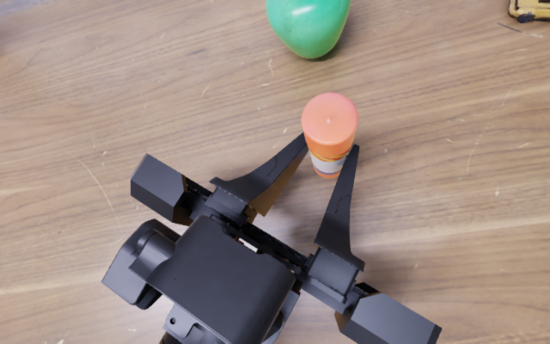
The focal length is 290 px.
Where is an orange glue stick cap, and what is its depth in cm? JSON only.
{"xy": [328, 140], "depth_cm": 13.7}
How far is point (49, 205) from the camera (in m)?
0.313
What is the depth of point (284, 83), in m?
0.289
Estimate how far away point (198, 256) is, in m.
0.106
